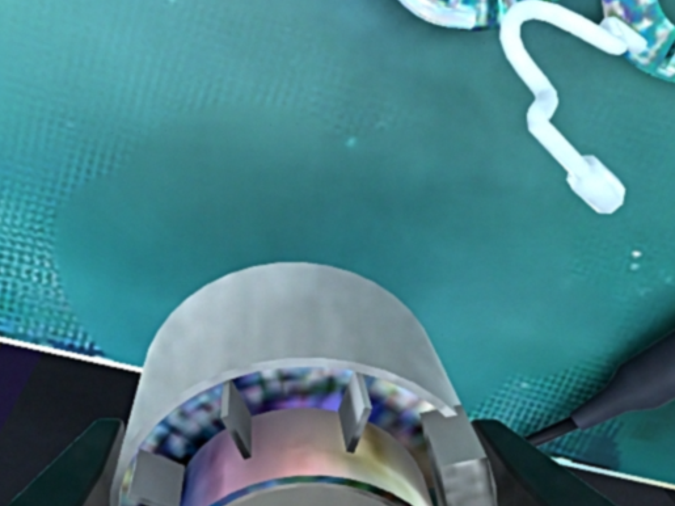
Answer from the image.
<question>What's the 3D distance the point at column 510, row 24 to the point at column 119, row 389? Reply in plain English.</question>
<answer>It's about 10.0 inches.</answer>
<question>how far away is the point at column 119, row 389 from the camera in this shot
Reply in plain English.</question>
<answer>Maybe 12.2 inches.</answer>
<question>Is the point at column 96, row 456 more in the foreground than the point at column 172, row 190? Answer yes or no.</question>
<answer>Yes</answer>
